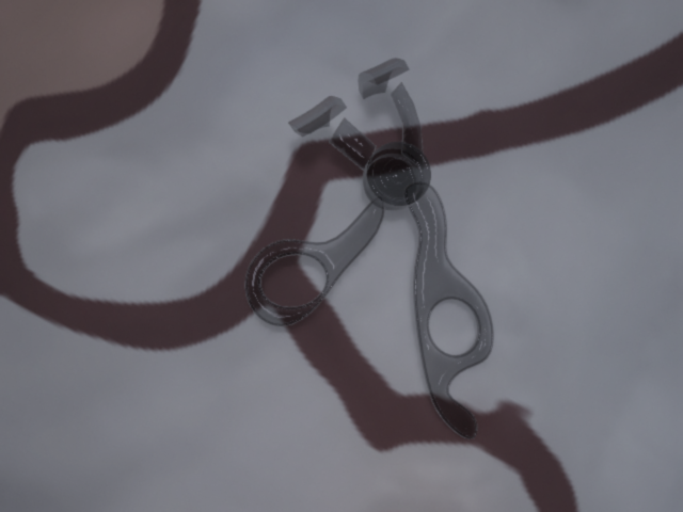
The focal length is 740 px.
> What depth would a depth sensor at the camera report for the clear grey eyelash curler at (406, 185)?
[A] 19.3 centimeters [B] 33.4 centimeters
[A] 19.3 centimeters
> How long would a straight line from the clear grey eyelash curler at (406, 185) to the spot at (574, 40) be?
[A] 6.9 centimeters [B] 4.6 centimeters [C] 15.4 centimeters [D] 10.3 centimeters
[A] 6.9 centimeters
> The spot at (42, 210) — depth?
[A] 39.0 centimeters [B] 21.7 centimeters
[B] 21.7 centimeters
